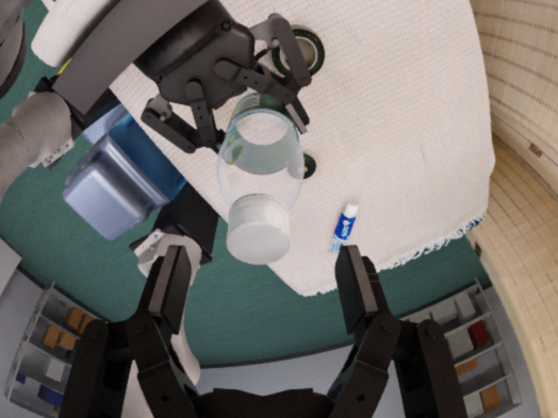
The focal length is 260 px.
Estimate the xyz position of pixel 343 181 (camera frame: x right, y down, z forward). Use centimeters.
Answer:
(14.7, -6.2, 56.9)

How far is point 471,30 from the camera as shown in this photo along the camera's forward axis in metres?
0.33

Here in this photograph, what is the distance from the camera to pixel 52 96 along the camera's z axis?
0.35 meters

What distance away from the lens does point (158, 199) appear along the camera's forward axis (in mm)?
637

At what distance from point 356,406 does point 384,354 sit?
0.02 metres

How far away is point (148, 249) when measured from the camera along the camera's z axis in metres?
0.66

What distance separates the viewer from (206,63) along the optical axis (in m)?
0.15

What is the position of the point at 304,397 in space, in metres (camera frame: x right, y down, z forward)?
(0.009, 0.058, 0.064)

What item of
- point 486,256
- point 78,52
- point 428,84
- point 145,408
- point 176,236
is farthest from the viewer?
point 486,256

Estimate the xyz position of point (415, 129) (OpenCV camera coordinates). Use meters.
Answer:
(0.301, -0.170, 0.484)

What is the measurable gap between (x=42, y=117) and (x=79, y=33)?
487 millimetres

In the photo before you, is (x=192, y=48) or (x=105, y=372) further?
(x=192, y=48)

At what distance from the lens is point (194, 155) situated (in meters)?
0.51

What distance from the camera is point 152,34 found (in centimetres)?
7.9

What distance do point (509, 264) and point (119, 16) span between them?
1067 millimetres

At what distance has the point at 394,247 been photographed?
29.09 inches

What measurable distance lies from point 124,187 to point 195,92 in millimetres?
508

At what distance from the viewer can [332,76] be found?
413 millimetres

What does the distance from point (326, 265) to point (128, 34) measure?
30.36 inches

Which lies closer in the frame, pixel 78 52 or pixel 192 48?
pixel 78 52

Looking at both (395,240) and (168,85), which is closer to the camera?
(168,85)

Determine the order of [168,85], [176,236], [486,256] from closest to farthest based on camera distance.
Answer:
[168,85] → [176,236] → [486,256]

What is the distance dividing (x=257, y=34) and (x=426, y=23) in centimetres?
41.6
